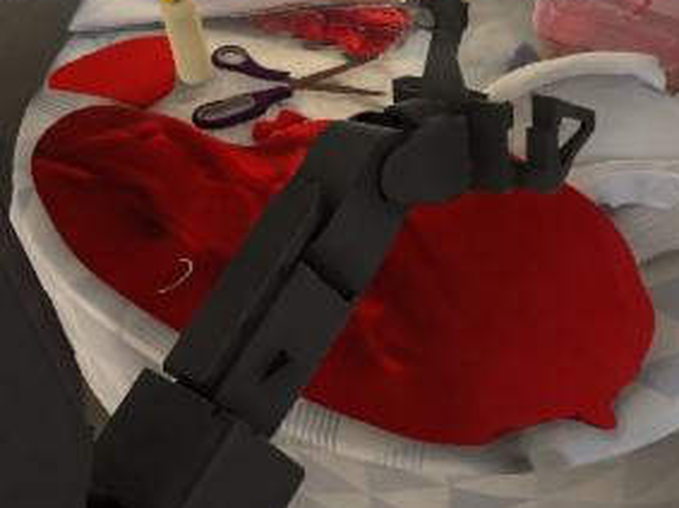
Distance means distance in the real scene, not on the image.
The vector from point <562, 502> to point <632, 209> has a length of 9.1 inches.
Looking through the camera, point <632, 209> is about 42.4 inches away.
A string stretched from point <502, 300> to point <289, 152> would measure 11.9 inches.
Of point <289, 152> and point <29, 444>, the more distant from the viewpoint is point <289, 152>.
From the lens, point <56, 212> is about 51.0 inches away.
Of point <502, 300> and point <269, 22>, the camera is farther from point <269, 22>.
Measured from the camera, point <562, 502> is 43.0 inches away.
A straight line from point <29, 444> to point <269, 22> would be 30.8 inches long.
